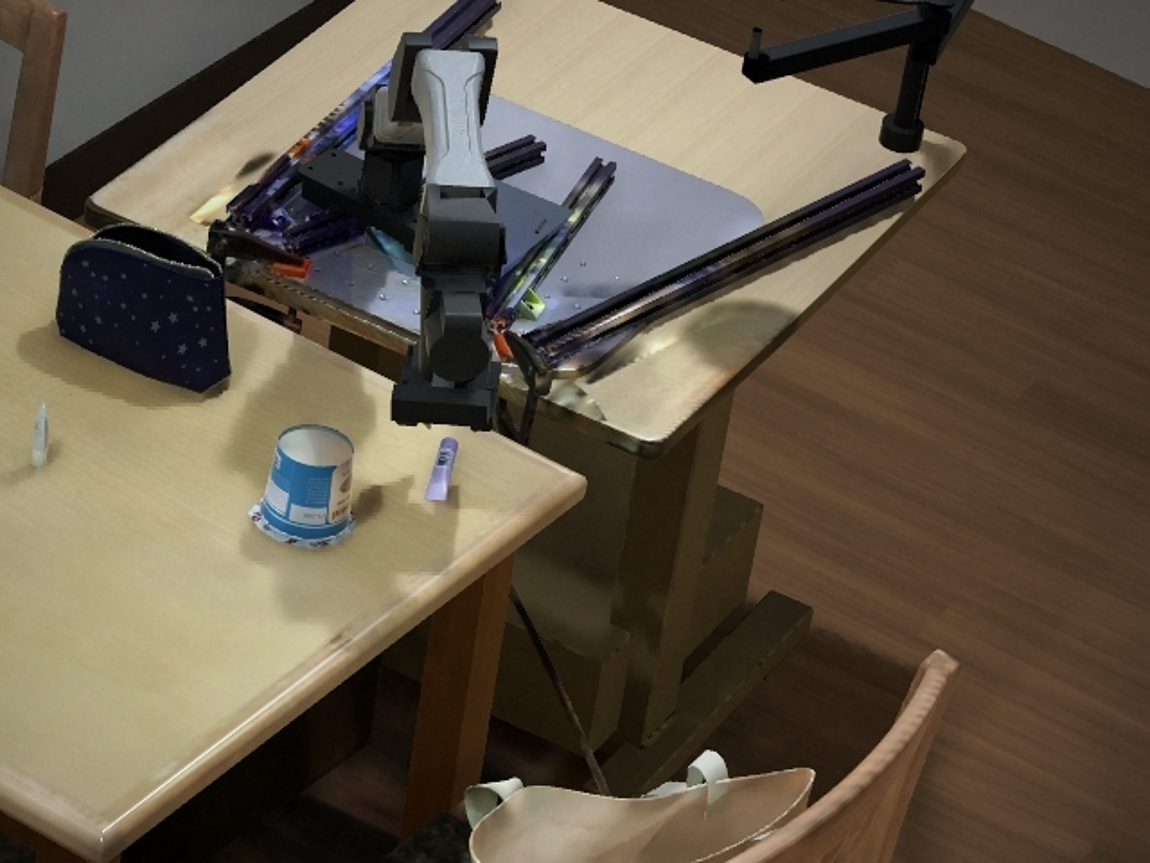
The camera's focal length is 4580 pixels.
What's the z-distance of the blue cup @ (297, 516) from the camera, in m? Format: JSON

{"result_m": 4.31}

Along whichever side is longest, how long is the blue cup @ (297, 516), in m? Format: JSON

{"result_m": 0.12}

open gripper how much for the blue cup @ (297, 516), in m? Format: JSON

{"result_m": 0.08}

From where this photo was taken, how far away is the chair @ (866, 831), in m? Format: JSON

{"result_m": 4.15}

